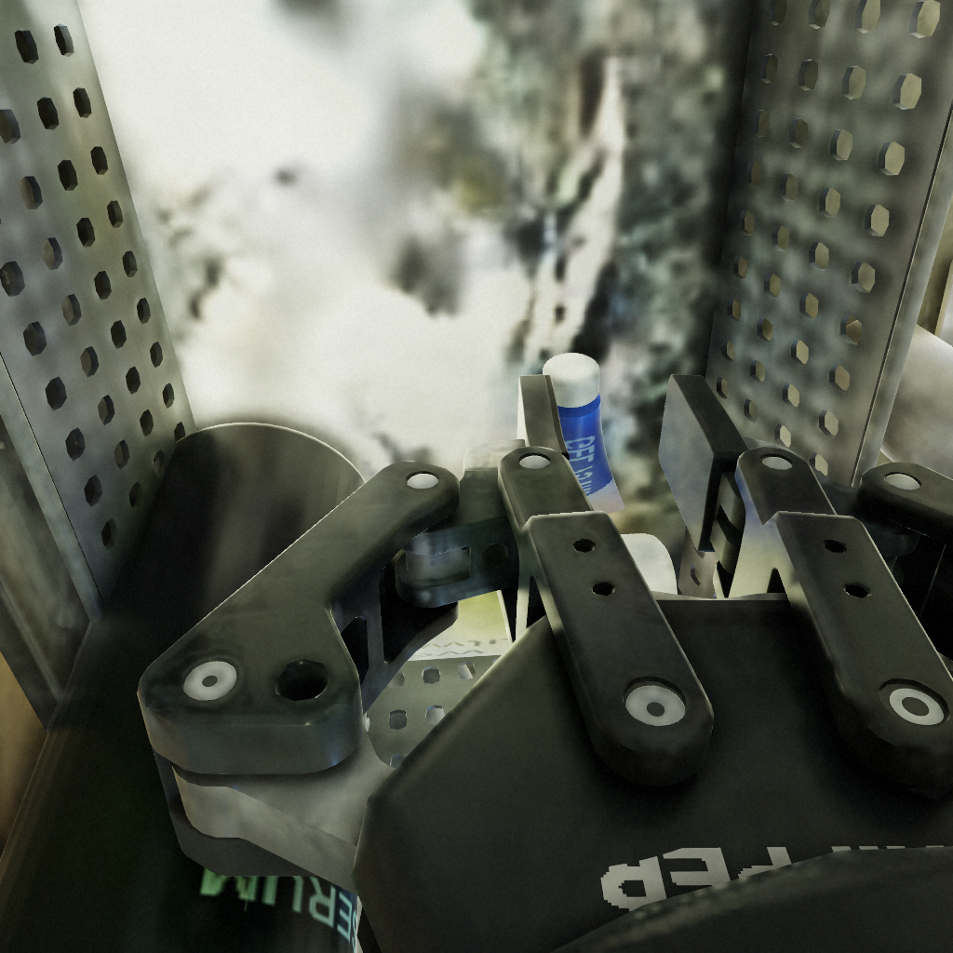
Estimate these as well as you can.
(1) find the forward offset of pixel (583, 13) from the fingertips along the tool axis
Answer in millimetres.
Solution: About 21 millimetres
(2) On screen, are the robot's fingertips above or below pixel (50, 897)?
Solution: Above
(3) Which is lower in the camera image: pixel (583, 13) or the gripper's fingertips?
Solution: The gripper's fingertips
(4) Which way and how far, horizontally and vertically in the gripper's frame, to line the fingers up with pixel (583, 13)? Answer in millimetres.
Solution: Left by 7 millimetres / up by 77 millimetres
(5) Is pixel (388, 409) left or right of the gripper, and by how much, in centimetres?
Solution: Left by 5.0 centimetres
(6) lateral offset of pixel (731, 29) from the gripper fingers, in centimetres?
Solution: Right by 2.4 centimetres
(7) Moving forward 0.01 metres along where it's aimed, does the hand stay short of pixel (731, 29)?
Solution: Yes
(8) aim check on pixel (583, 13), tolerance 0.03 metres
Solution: No
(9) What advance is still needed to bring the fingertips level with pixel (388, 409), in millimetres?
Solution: About 21 millimetres
